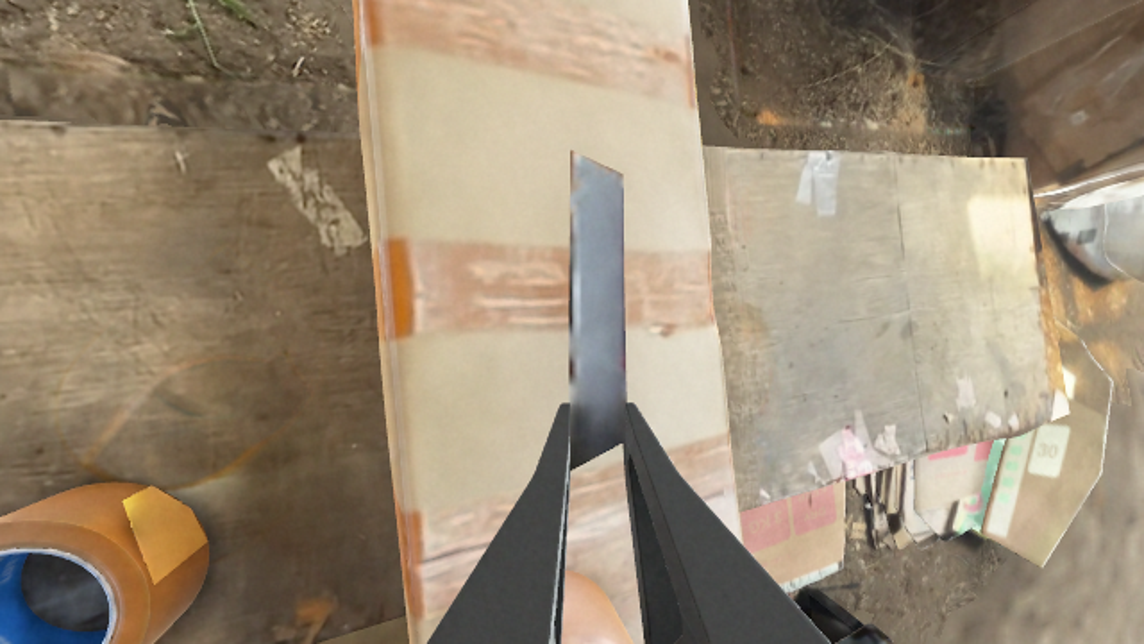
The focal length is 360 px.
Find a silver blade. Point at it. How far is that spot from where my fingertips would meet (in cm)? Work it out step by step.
Where the fingertips would meet: at (597, 414), depth ≈ 12.1 cm
Silver blade: at (597, 220), depth ≈ 11.7 cm
Forward = object depth − fingertip depth = 11.7 − 12.1 = -0.4 cm
Right of the fingertips ≈ 0.0 cm
Down from the fingertips ≈ -6.4 cm
Distance = √(forward² + right² + down²) = √((-0.4)² + 0.0² + (-6.4)²) = 6.4 cm
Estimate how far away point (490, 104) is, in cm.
16.7
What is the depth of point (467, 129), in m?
0.163
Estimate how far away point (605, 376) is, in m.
0.116
